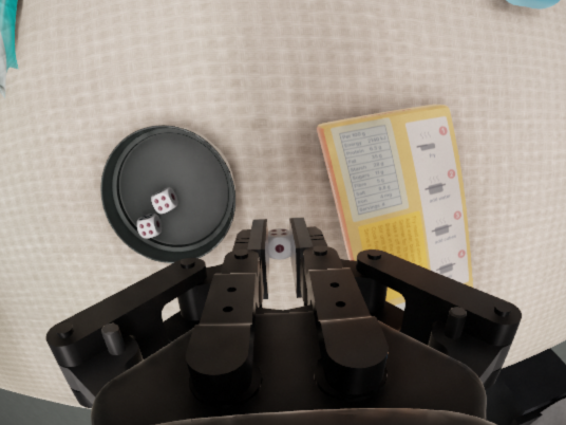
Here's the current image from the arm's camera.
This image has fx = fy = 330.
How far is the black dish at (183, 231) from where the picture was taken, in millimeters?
199 mm
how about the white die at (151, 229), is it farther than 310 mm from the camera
No
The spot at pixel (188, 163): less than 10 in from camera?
Yes
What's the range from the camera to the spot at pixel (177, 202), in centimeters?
19.3 cm
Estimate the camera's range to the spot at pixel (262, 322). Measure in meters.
0.080 m
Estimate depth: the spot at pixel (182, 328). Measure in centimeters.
10.5 cm
